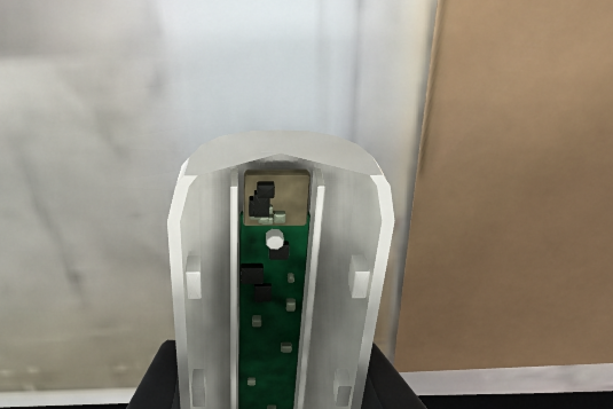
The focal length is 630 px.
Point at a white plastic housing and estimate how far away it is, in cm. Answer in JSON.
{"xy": [311, 212], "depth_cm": 9.1}
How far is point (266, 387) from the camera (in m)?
0.110
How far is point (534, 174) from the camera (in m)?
0.135
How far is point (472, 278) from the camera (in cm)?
15.3
